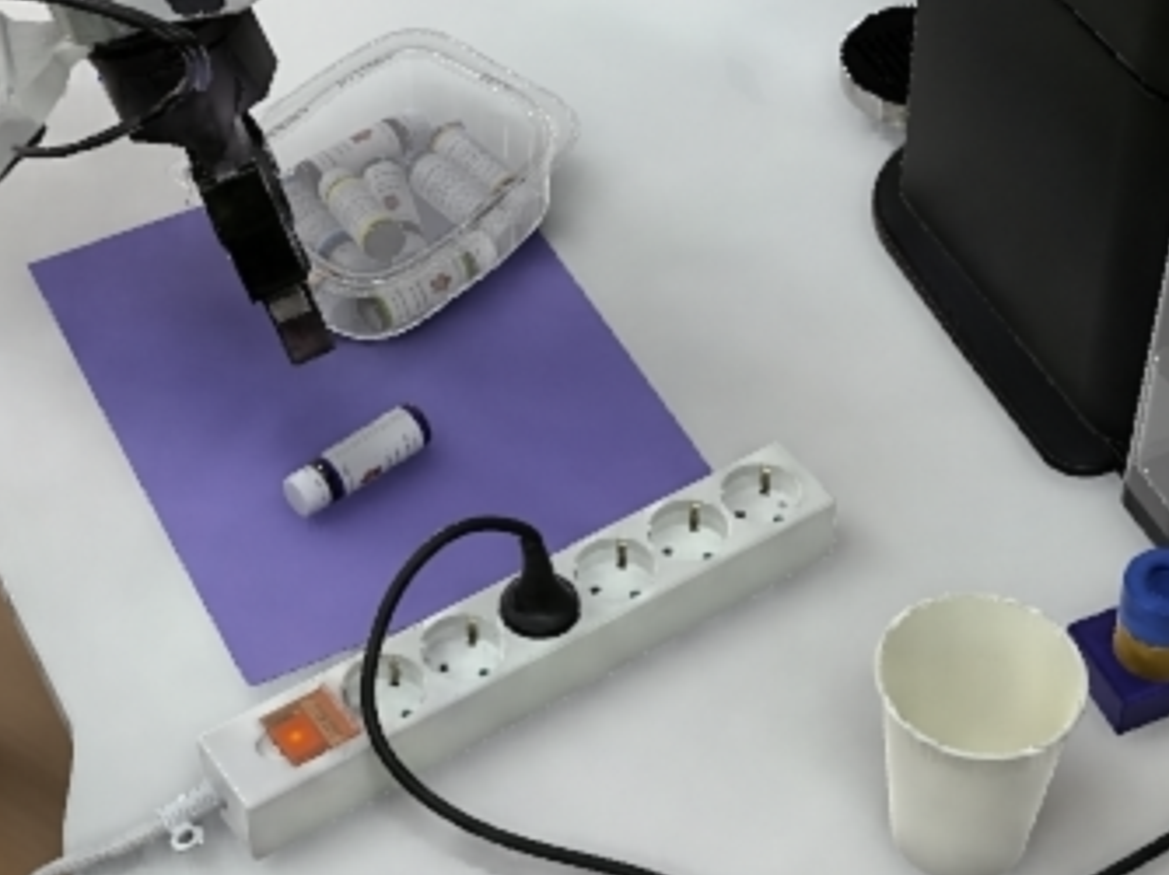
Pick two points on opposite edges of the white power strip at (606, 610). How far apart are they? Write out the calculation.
Physical span ≈ 6.0 cm
Edges: (572, 546), (633, 660)
Span in pixels = sqrt((633 - 572)^2 + (660 - 546)^2) = 129 px
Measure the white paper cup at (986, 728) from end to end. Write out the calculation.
Physical span ≈ 12.7 cm
Edges: (970, 592), (1004, 874)
Span in pixels = sqrt((1004 - 970)^2 + (874 - 592)^2) = 284 px
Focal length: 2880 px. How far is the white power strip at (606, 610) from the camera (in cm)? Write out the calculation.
Distance from the camera = focal length * physical span / span in pixels = 2880 * 6.0 / 129 = 134.0 cm
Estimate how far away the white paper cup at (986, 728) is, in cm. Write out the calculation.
Distance from the camera = focal length * physical span / span in pixels = 2880 * 12.7 / 284 = 128.8 cm
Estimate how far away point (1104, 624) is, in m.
1.321
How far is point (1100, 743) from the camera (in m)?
1.303
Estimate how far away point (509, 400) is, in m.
1.468
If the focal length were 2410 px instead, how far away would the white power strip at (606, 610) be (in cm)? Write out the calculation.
Distance from the camera = focal length * physical span / span in pixels = 2410 * 6.0 / 129 = 112.1 cm
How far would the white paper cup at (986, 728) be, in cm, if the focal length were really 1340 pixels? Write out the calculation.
Distance from the camera = focal length * physical span / span in pixels = 1340 * 12.7 / 284 = 59.9 cm
